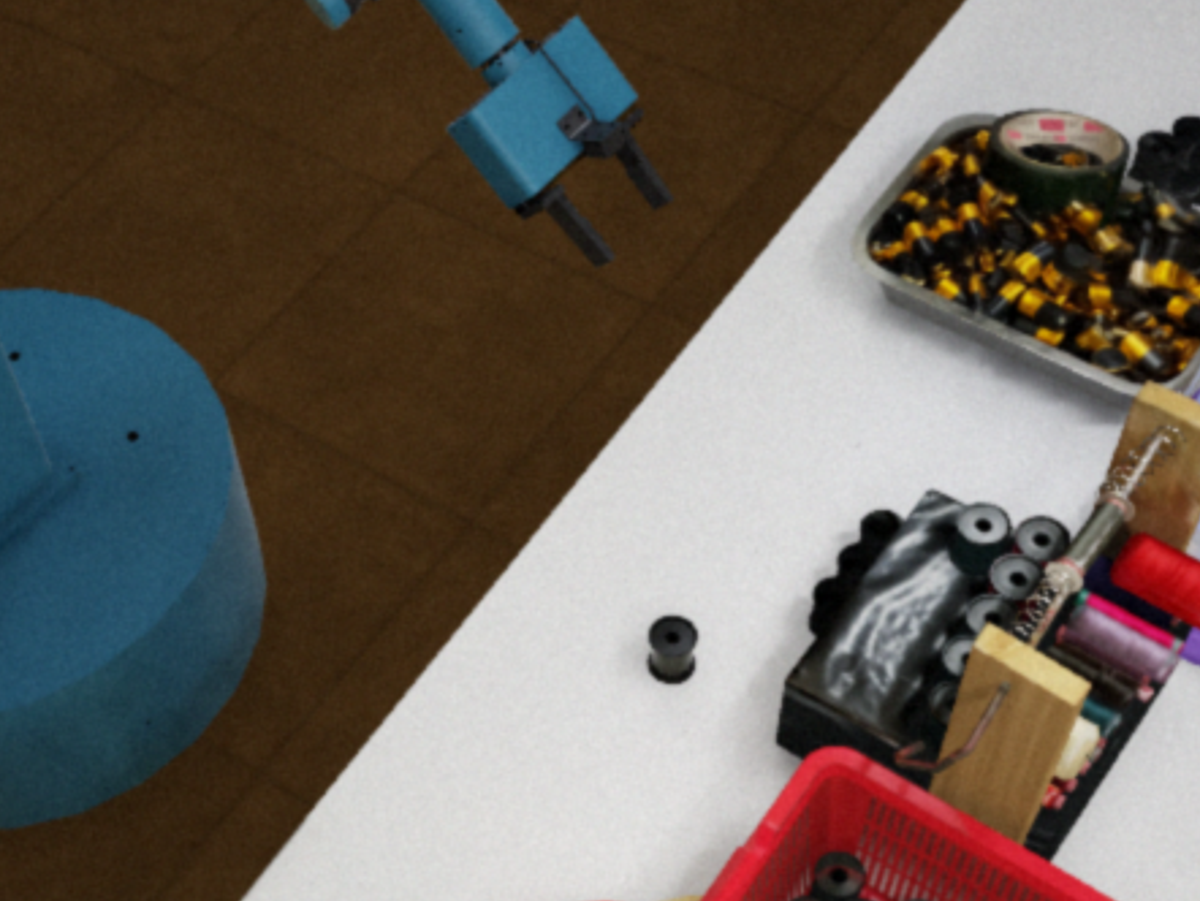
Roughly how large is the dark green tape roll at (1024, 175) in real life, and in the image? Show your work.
True size ≈ 9.1 cm
Edge pixels: (982, 158), (1117, 191)
Size in pixels = √((1117 - 982)² + (191 - 158)²) = 139 px
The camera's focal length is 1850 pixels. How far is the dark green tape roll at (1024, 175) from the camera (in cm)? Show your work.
Distance = focal length · true size / size in pixels = 1850 · 9.1 / 139 = 121.1 cm
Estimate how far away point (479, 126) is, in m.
1.451
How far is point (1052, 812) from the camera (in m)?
1.018
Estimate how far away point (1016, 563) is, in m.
1.074
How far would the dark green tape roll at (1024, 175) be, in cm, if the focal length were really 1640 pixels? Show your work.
Distance = focal length · true size / size in pixels = 1640 · 9.1 / 139 = 107.4 cm
